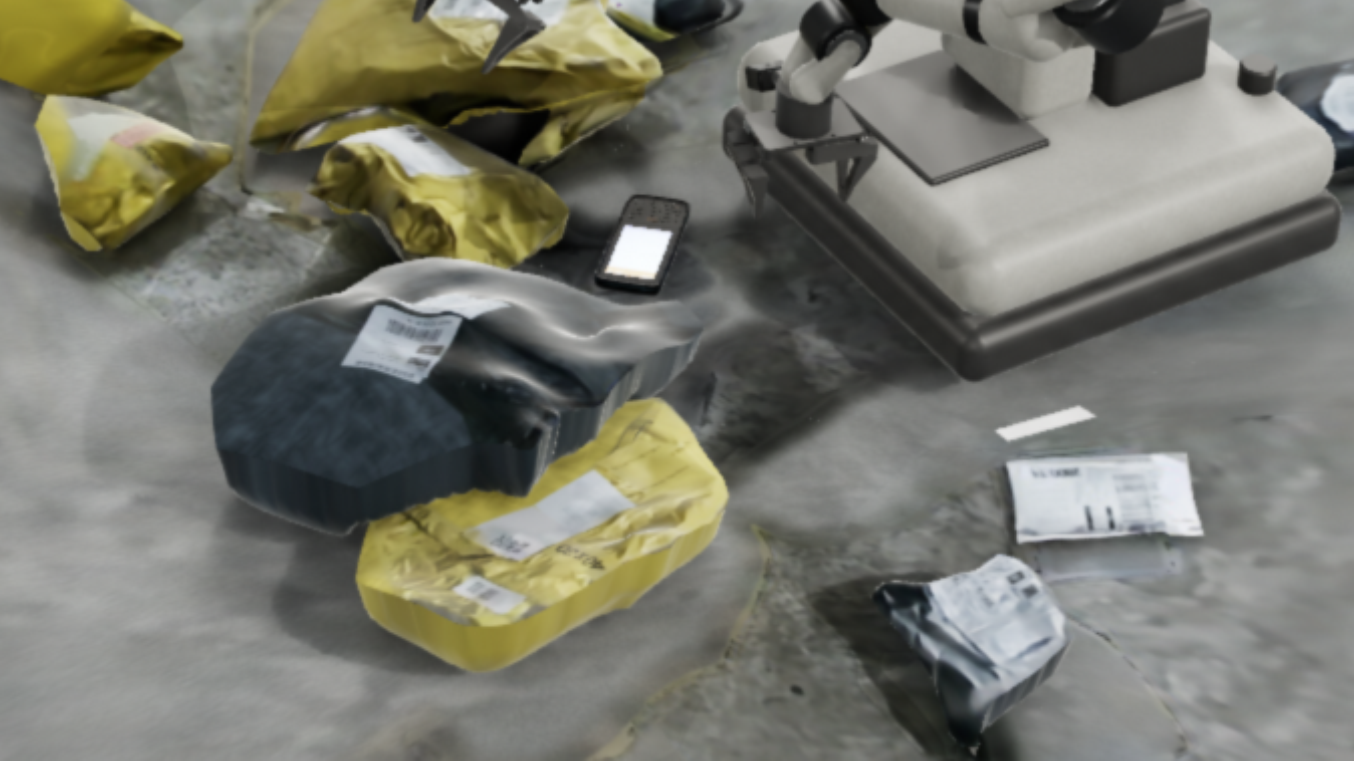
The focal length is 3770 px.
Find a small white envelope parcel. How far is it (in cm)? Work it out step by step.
Position in the image: (1107, 492)
Opposite edges: (1014, 502), (1193, 493)
Span in pixels = √((1193 − 1014)² + (502 − 493)²) = 179 px
Real span ≈ 17.6 cm
Depth = focal length × real span / span in pixels = 3770 × 17.6 / 179 = 370.7 cm
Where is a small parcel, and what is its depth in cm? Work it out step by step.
Position in the image: (999, 603)
Opposite edges: (926, 670), (1055, 596)
Span in pixels = √((1055 − 926)² + (670 − 596)²) = 149 px
Real span ≈ 14.3 cm
Depth = focal length × real span / span in pixels = 3770 × 14.3 / 149 = 361.8 cm
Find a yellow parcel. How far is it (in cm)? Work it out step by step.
Position in the image: (603, 559)
Opposite edges: (377, 622), (713, 465)
Span in pixels = √((713 − 377)² + (622 − 465)²) = 371 px
Real span ≈ 36.7 cm
Depth = focal length × real span / span in pixels = 3770 × 36.7 / 371 = 372.9 cm
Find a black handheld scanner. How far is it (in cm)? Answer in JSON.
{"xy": [623, 258], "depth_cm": 398.5}
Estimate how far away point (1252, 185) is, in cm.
386.9
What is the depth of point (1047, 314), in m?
3.79
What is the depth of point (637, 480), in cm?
361.2
